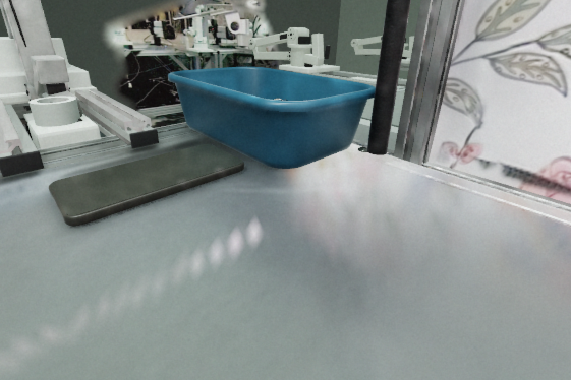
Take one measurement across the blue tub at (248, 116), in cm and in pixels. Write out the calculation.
Real size ≈ 21.9 cm
Opposite edges: (181, 103), (356, 131)
Size in pixels = √((356 - 181)² + (131 - 103)²) = 177 px
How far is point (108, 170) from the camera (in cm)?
27.5
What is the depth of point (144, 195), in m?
0.237
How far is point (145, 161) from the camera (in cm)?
29.6
